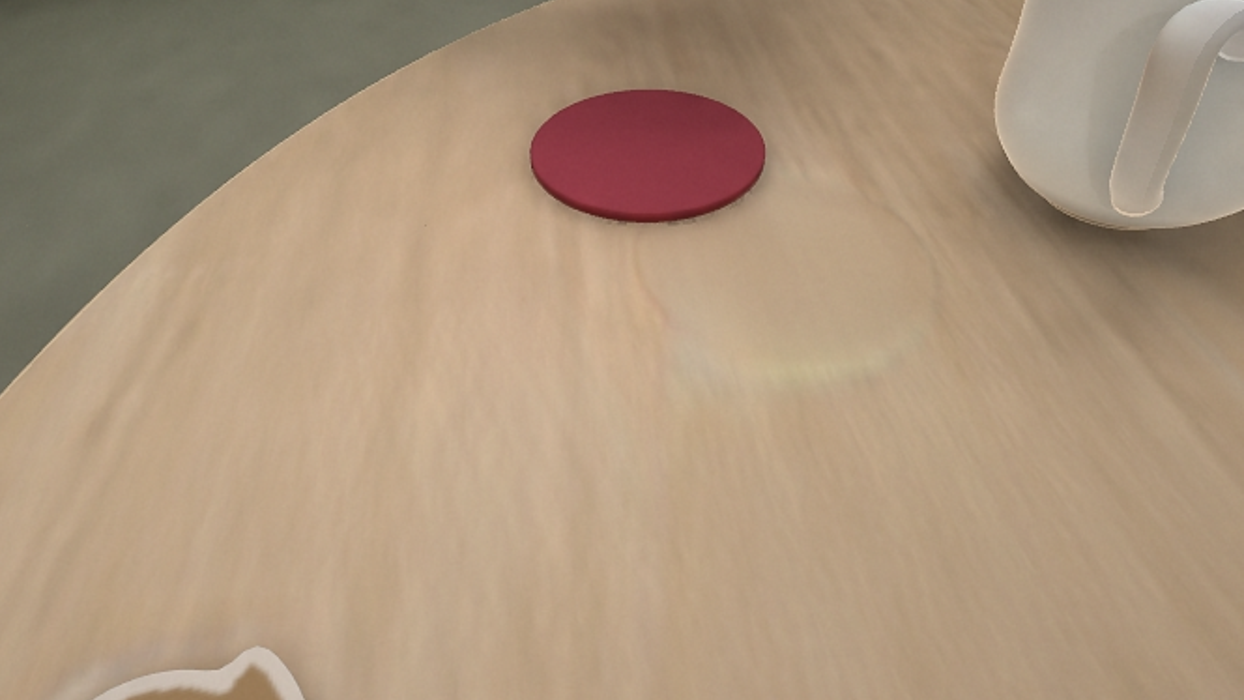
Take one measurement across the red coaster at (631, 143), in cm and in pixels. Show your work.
True span ~ 9.1 cm
Edge pixels: (529, 156), (764, 156)
Span in the image = 764 - 529 = 235 px
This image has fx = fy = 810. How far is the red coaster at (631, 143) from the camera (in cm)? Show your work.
Depth = focal length * true span / span in the image = 810 * 9.1 / 235 = 31.4 cm
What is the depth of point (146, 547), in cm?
20.6
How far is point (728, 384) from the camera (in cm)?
23.3
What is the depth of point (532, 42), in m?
0.419
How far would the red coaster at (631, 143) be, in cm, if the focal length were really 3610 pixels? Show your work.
Depth = focal length * true span / span in the image = 3610 * 9.1 / 235 = 139.8 cm
